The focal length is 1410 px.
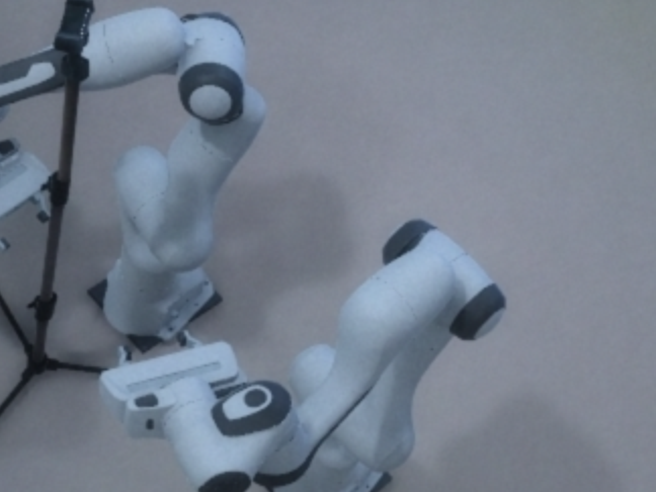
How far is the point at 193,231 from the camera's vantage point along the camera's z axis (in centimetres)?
246.7

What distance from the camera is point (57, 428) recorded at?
264.3 centimetres

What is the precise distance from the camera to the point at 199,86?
2.245 meters

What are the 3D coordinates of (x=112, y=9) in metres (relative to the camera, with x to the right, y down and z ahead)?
(-0.490, -0.540, 3.244)

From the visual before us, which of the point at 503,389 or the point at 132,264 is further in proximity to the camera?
the point at 503,389

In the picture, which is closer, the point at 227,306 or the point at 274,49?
the point at 227,306

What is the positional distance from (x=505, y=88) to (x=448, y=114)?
0.187 m

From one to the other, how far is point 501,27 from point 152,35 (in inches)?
57.35

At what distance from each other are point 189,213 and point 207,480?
0.655 m

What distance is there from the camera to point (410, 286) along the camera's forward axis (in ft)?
6.740

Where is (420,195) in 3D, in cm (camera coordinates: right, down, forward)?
(20.6, -11.3, 314.5)

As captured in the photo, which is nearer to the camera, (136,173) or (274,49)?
(136,173)

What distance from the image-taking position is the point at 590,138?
11.035 feet

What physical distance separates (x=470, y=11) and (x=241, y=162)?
80.6 cm

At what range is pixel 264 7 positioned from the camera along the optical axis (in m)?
3.357

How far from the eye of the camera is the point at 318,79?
326.8 cm

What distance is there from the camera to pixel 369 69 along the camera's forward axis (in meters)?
3.322

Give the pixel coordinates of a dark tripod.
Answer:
(59, 191)
